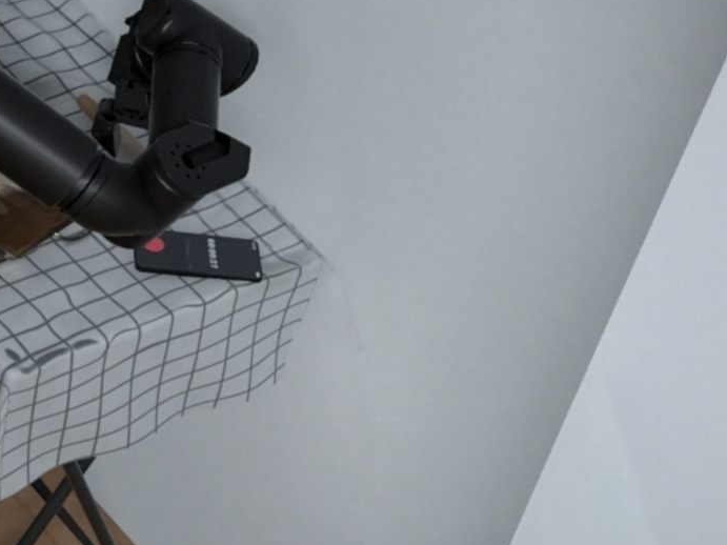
Of the black smartphone at (244, 253) and the spot at pixel (96, 143), the one in front from the camera's view is the spot at pixel (96, 143).
Between the spot at pixel (22, 110) and the spot at pixel (82, 104), the greater distance from the camera belongs to the spot at pixel (82, 104).
The estimated depth of the spot at pixel (202, 121) from the camera is 2.49 m.
